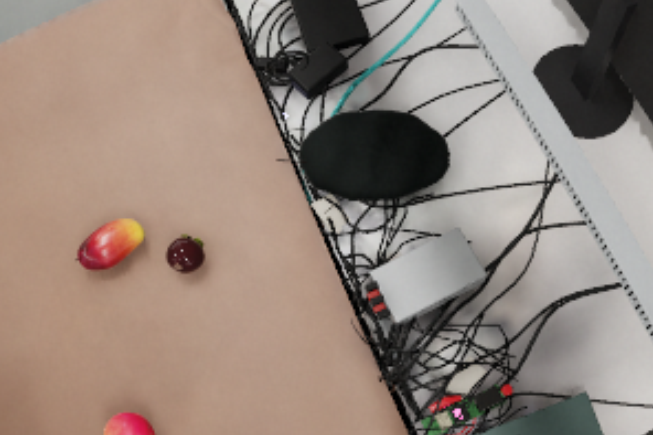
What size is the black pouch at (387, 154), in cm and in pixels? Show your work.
Physical size ≈ 25.8 cm
Edges: (297, 154), (450, 154)
Size in the image = 450 - 297 = 153 px
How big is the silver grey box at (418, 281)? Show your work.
Physical size ≈ 18.2 cm
Edges: (372, 305), (474, 253)
Size in the image = sqrt((474 - 372)^2 + (305 - 253)^2) = 114 px
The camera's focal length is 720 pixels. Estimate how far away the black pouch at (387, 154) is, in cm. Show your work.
Depth = focal length * physical size / size in the image = 720 * 25.8 / 153 = 121.4 cm
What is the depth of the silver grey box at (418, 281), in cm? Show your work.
Depth = focal length * physical size / size in the image = 720 * 18.2 / 114 = 114.9 cm
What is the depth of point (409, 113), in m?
1.249
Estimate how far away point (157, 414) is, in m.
1.046
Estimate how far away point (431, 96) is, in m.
1.301
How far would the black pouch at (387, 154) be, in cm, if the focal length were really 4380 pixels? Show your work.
Depth = focal length * physical size / size in the image = 4380 * 25.8 / 153 = 738.6 cm
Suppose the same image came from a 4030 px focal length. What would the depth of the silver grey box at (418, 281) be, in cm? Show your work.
Depth = focal length * physical size / size in the image = 4030 * 18.2 / 114 = 643.4 cm
